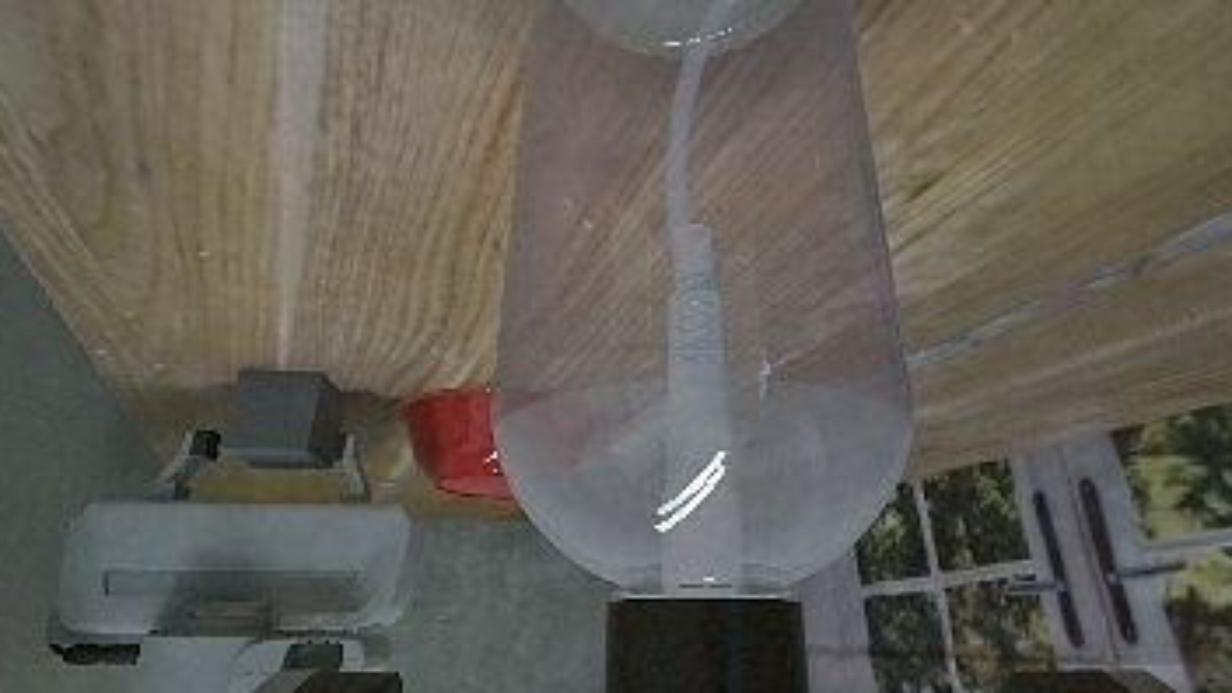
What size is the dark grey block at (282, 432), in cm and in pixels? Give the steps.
True size ~ 6.5 cm
Opposite edges: (281, 468), (285, 371)
Size in pixels = sqrt((285 - 281)**2 + (468 - 371)**2) = 97 px
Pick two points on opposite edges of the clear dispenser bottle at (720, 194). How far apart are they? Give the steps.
True size ~ 6.0 cm
Opposite edges: (514, 194), (877, 194)
Size in pixels = 877 - 514 = 363 px
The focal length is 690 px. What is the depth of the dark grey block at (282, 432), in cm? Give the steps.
Depth = focal length * true size / size in pixels = 690 * 6.5 / 97 = 46.2 cm
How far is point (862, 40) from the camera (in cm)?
20.1
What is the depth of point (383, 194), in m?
0.272
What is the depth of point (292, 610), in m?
0.393
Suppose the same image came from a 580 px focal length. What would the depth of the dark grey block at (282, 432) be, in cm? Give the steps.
Depth = focal length * true size / size in pixels = 580 * 6.5 / 97 = 38.9 cm
